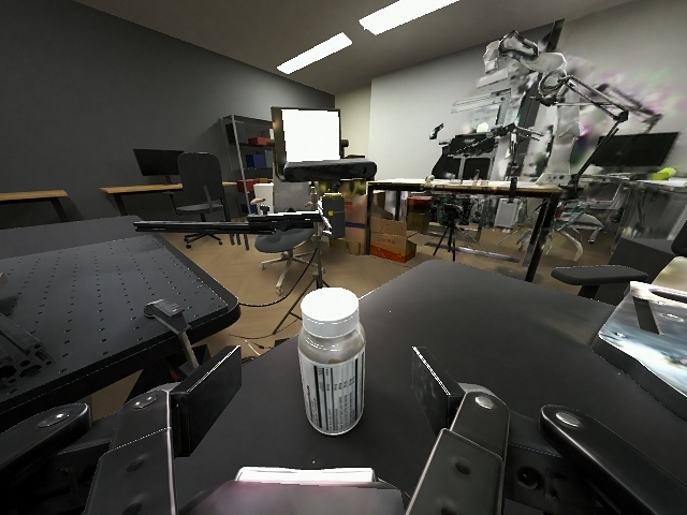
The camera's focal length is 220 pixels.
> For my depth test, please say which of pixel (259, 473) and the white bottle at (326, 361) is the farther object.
the white bottle at (326, 361)
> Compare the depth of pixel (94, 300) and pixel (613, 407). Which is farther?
pixel (94, 300)
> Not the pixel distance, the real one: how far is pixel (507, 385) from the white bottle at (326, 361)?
18.7 cm
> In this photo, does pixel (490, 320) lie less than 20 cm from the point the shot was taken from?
nope
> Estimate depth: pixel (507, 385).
20.4 cm
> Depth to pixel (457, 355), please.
23.7 cm
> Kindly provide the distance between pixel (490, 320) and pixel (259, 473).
32.8 cm
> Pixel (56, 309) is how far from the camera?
32.1 cm
